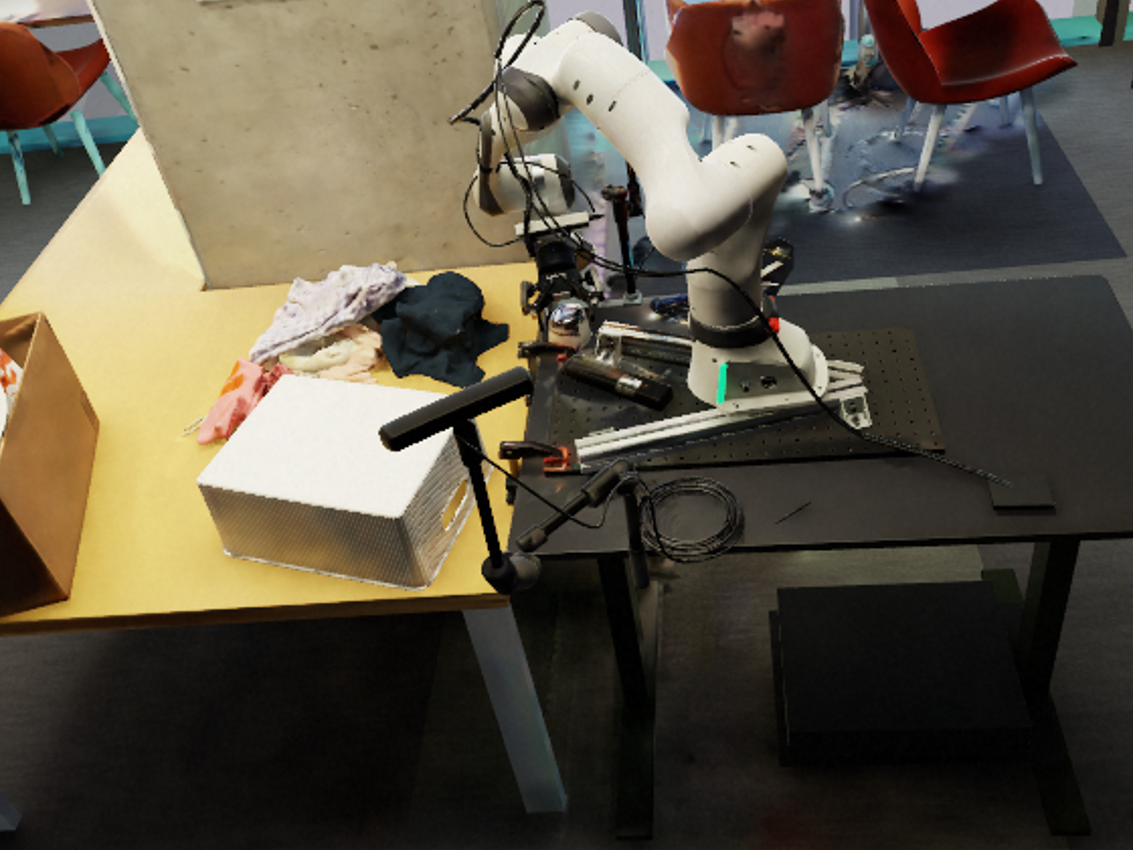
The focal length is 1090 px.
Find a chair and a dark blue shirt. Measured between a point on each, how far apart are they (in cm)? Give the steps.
Chair: at (796, 61), depth ≈ 343.8 cm
Dark blue shirt: at (442, 330), depth ≈ 205.0 cm
Difference across the image ≈ 127.1 cm
Depth difference = 343.8 - 205.0 = 138.8 cm
Total distance = √(difference across the image² + depth difference²) = √(127.1² + 138.8²) = 188.2 cm
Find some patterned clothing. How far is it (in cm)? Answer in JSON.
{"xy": [324, 306], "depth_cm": 214.5}
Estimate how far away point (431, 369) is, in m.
2.085
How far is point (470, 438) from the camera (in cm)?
117.8
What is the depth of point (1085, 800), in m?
2.050
